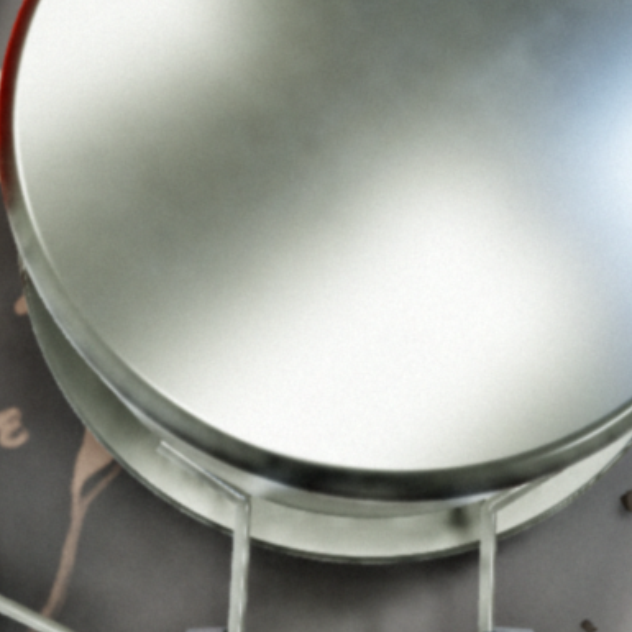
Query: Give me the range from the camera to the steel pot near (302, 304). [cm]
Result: 9.6
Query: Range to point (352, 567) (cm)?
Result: 13.9
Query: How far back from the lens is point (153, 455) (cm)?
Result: 12.4
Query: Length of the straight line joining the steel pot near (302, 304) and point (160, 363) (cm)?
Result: 1.5
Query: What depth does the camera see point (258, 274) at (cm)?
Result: 9.6
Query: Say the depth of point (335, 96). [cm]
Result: 10.2
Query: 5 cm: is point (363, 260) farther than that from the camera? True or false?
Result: True.
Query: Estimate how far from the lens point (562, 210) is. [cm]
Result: 10.0
